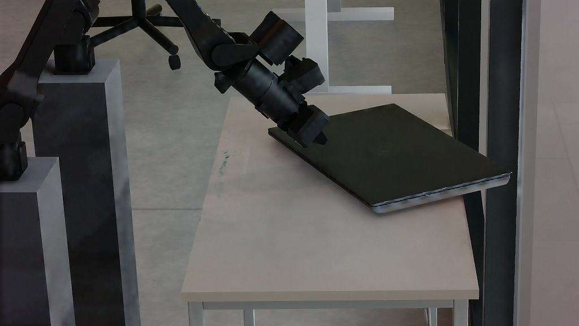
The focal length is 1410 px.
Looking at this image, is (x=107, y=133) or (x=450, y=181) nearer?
(x=450, y=181)

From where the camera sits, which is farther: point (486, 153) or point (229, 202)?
point (486, 153)

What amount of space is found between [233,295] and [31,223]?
14.31 inches

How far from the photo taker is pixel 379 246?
2010mm

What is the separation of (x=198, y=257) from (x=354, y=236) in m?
0.230

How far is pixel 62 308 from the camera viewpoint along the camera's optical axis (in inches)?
86.92

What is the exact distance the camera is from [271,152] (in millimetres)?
2366

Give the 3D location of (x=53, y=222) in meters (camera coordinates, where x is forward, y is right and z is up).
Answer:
(2.156, -0.360, -0.090)

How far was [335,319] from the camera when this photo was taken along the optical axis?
11.042 feet

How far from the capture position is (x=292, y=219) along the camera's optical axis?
2.108 meters

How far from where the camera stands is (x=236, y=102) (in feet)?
8.562

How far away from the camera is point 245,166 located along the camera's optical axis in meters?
2.311

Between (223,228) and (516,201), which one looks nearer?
(223,228)

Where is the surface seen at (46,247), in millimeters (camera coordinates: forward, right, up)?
(2108, -364, -126)

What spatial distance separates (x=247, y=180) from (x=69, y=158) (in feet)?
1.532

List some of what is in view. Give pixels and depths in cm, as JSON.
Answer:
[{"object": "black laptop", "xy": [389, 167], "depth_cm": 222.3}]

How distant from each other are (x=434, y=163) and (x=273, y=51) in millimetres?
314

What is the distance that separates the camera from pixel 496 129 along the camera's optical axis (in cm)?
239.0
